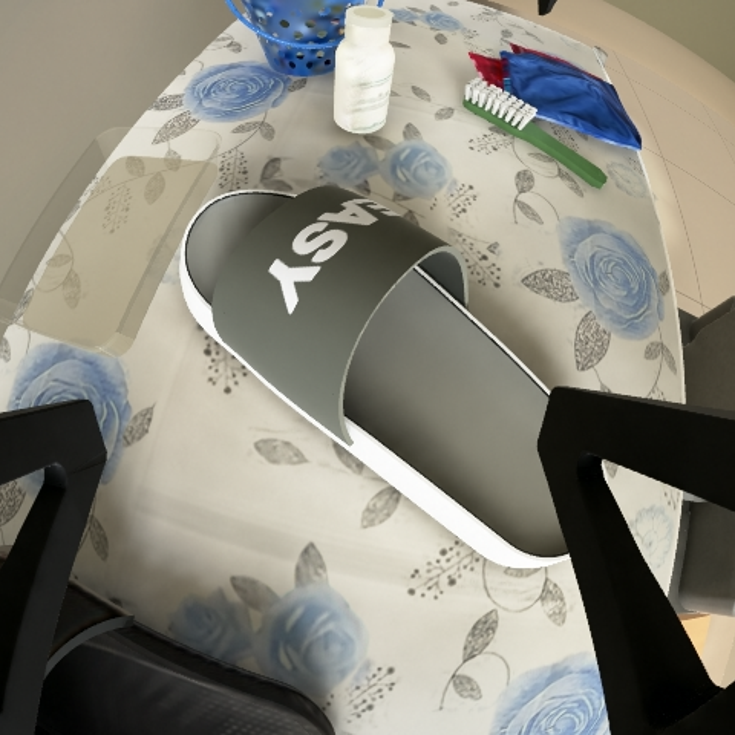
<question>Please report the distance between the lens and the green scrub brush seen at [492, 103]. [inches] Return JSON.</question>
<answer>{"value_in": 11}</answer>
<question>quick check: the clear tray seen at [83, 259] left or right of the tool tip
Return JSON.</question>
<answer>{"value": "left"}</answer>
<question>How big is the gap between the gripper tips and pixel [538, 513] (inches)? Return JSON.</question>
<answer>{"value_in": 7}</answer>
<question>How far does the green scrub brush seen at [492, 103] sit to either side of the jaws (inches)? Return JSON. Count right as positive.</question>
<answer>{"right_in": 6}</answer>
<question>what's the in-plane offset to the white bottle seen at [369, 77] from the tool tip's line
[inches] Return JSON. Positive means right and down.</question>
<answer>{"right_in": 1, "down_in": -5}</answer>
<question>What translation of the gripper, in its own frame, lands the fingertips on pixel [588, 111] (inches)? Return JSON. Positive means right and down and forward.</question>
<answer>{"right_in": 10, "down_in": -6, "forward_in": 13}</answer>
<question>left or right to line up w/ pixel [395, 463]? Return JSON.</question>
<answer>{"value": "right"}</answer>
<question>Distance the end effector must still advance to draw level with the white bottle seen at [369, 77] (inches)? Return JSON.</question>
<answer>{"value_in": 9}</answer>
